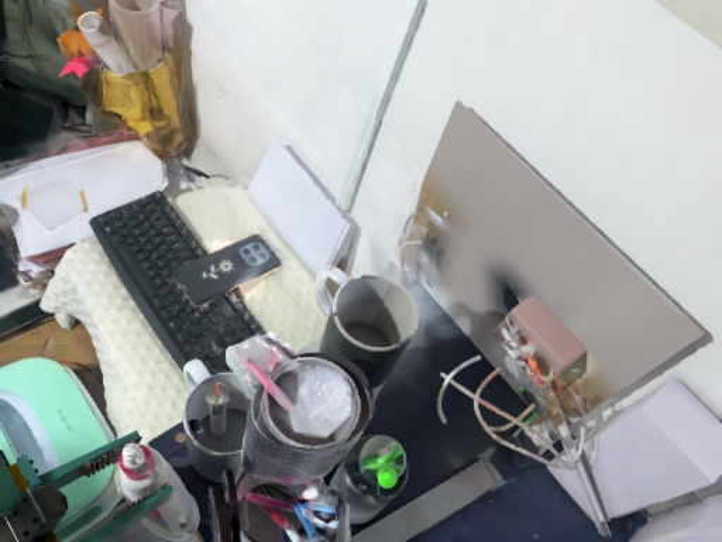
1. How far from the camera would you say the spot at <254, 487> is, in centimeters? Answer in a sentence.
By my estimate, the spot at <254, 487> is 61 centimeters from the camera.
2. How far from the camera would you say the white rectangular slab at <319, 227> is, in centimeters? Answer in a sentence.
Along the camera's viewing axis, the white rectangular slab at <319, 227> is 94 centimeters out.
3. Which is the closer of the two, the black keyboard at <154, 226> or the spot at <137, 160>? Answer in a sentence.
Of the two, the black keyboard at <154, 226> and the spot at <137, 160>, the one nearest the camera is the black keyboard at <154, 226>.
